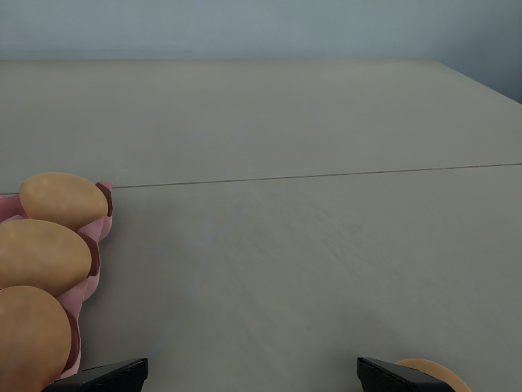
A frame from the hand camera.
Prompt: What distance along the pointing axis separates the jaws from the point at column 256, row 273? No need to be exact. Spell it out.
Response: Twelve centimetres

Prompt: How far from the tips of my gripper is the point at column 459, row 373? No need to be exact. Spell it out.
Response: Fourteen centimetres

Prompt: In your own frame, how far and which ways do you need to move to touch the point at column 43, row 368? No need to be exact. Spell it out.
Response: Nine centimetres to the left / two centimetres down / three centimetres forward

